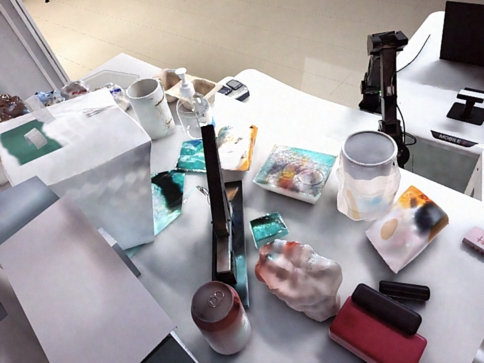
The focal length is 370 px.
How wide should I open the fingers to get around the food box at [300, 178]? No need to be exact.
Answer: About 13 cm.
